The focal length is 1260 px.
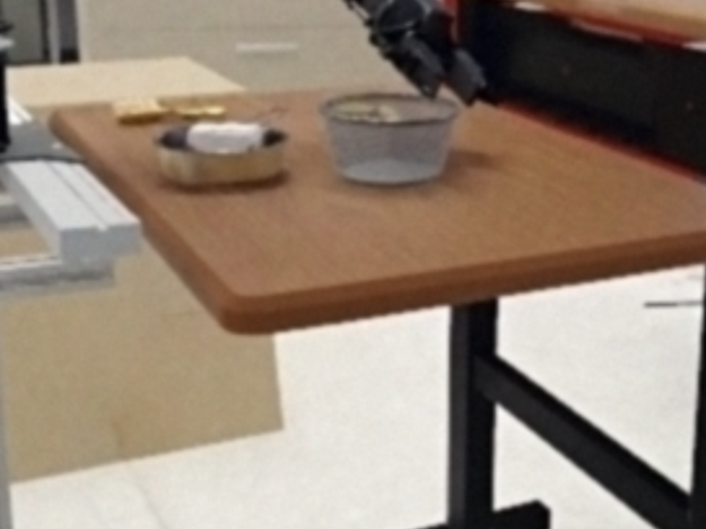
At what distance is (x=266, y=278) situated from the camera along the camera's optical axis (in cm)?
75.3

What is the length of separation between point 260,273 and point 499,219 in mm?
192

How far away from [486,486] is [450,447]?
0.061 metres

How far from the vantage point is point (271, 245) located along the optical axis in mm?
816

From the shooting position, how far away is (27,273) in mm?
753

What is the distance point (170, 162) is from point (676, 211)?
37.8cm

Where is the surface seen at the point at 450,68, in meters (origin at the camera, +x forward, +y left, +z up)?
(1.017, -0.079, 0.160)

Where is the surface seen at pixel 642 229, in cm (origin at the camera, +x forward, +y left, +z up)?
(84.1, -19.6, 2.3)

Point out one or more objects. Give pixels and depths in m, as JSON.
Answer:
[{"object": "silver mesh basket", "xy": [408, 128], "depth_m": 0.923}, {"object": "metal pan", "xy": [201, 172], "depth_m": 0.947}]

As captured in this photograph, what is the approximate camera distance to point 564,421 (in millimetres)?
1232

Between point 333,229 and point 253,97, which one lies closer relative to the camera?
point 333,229

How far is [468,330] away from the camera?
138.9 centimetres

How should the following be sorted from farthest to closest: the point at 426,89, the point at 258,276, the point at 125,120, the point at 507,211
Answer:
the point at 125,120
the point at 426,89
the point at 507,211
the point at 258,276

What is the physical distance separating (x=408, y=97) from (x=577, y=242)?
25.7 centimetres

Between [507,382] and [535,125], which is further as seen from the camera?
[507,382]

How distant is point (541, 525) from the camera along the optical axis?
154.0 centimetres

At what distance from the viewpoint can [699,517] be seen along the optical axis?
103.2 centimetres

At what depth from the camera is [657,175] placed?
3.222 ft
